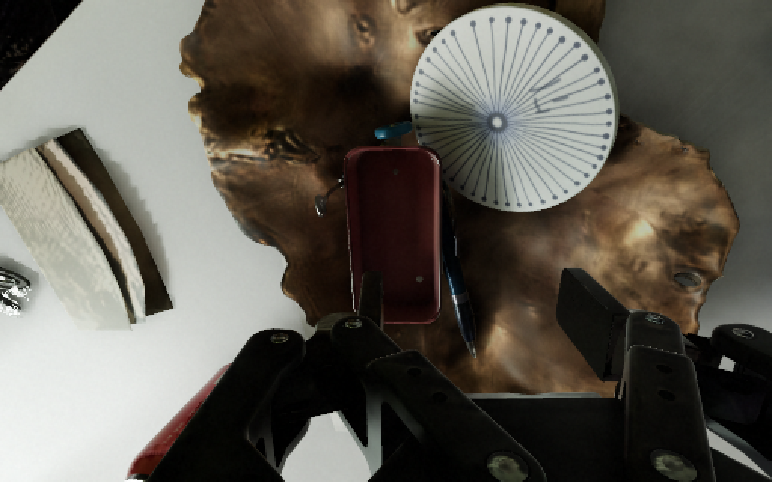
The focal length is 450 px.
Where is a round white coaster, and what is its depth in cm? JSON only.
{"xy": [529, 115], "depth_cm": 21.2}
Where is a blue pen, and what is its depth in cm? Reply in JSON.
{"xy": [463, 318], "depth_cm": 28.5}
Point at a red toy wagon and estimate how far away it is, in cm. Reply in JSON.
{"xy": [391, 173], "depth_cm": 24.7}
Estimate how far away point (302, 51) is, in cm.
24.6
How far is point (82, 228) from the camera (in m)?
0.366
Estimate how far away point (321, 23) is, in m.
0.233
